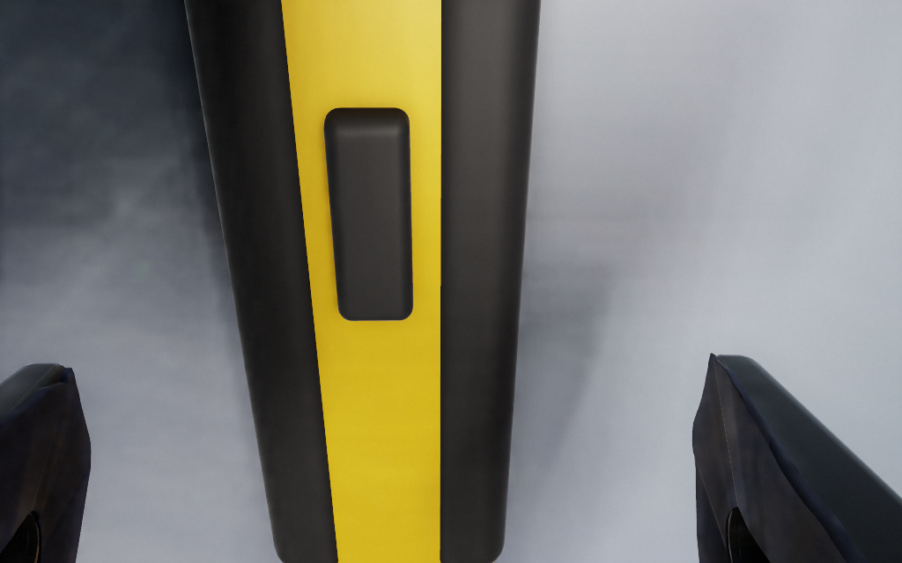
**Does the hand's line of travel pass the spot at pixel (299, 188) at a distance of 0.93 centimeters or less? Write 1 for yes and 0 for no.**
0

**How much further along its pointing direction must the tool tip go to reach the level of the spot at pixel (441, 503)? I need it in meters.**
0.014

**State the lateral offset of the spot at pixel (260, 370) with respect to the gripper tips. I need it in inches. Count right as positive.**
-0.6

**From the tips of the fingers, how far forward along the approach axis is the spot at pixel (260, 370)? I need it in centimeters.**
1.3

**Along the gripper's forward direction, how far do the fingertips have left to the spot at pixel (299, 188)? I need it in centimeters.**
1.3

